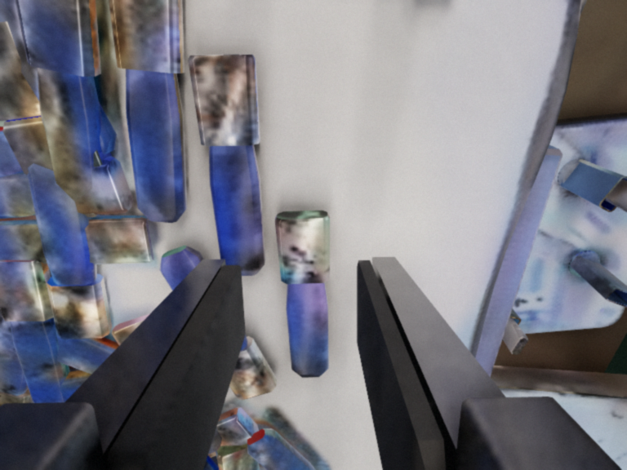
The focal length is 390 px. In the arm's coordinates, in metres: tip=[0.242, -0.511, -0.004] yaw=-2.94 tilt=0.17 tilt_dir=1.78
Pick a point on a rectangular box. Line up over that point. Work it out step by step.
Rectangular box: at (562, 380)
Where the gripper would land: (302, 236)
Gap right in the image ≈ 0.197 m
Gap up in the image ≈ -0.199 m
Image right, in the arm's axes = (cos(yaw), sin(yaw)) = (cos(-2.94), sin(-2.94)) = (-0.980, -0.200)
Image up, in the arm's axes = (-sin(yaw), cos(yaw)) = (0.200, -0.980)
Move = gap right · image right + gap up · image up = 0.197 · (-0.980, -0.200) + (-0.199) · (0.200, -0.980) = (-0.233, 0.156) m
Target = tip + move = (0.242, -0.511) + (-0.233, 0.156) = (0.009, -0.355) m
Distance to move = √((-0.233)² + 0.156²) = 0.280 m
Already lined up (within 0.02 m)? 0.280 ≥ 0.02, so no
